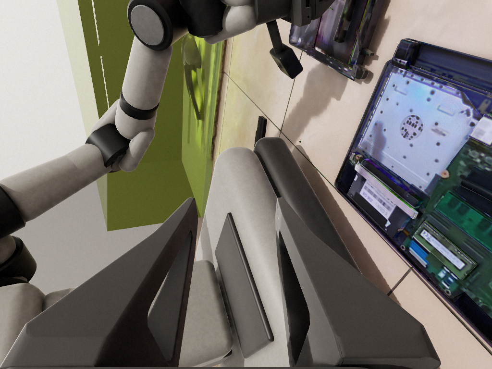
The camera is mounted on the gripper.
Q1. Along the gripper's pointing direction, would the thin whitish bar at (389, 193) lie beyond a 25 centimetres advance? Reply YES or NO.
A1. NO

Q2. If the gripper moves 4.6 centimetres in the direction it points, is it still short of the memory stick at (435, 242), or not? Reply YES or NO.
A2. YES

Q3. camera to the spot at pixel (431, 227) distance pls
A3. 31.5 centimetres or so.

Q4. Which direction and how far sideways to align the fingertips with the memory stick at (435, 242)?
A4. Should be 22.4 centimetres right.

